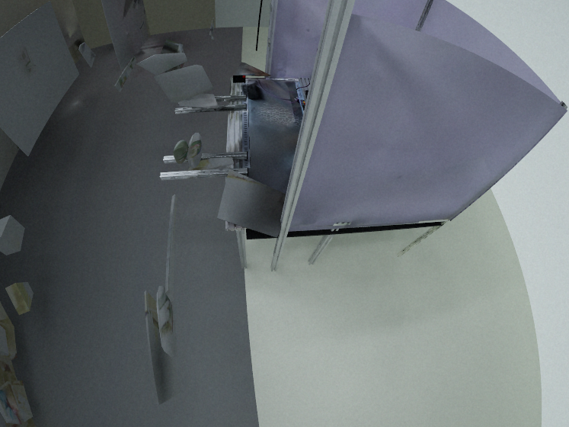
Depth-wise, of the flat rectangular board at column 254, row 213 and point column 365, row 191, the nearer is point column 365, row 191.
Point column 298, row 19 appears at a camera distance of 1.37 metres.
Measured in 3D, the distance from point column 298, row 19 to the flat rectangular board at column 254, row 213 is 1.31 metres.
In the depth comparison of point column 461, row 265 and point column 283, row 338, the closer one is point column 283, row 338.
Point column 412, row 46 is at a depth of 0.44 metres.
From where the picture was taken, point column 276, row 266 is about 1.76 metres away.
